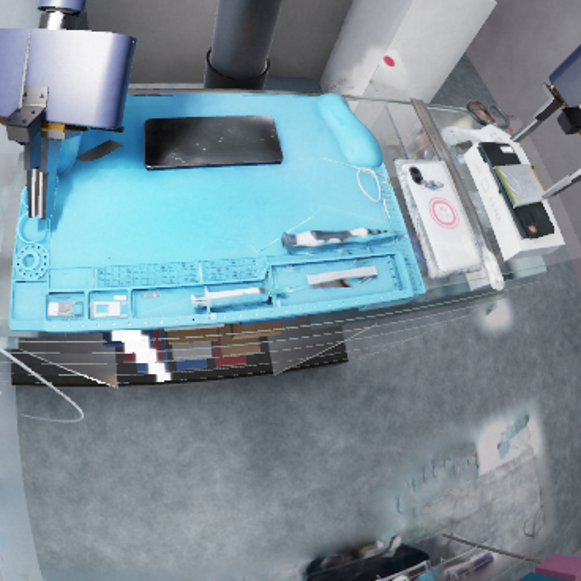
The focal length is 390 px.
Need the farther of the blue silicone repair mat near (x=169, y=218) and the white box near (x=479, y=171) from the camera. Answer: the white box
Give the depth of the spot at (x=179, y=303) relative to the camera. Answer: 14.5 inches
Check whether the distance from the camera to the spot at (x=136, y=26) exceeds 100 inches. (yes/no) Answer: no
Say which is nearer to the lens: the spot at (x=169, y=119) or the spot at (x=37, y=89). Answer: the spot at (x=37, y=89)
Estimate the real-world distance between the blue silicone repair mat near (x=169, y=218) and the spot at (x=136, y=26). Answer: 69.0 inches
